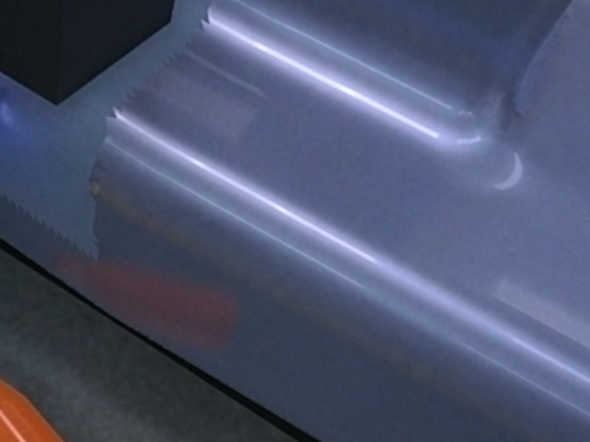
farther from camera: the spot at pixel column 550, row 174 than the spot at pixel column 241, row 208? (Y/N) Y
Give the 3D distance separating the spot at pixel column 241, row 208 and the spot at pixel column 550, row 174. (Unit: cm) Around 25.3 centimeters
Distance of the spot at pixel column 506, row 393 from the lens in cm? Around 45.5 centimeters
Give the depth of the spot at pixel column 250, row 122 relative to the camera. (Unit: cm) Around 51.4 centimeters
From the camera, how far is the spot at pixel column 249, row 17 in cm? Around 56.8 centimeters
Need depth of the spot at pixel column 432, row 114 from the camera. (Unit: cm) Around 55.6 centimeters
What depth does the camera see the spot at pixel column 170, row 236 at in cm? Around 48.5 centimeters
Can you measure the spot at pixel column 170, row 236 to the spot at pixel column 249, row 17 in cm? Around 19.4 centimeters
